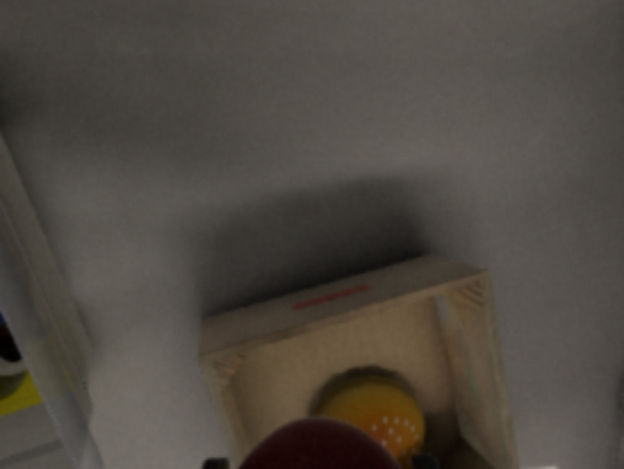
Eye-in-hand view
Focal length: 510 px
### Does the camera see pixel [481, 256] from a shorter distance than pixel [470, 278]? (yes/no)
No

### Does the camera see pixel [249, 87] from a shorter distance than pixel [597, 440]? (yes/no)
Yes

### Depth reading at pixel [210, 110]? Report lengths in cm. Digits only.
26.0

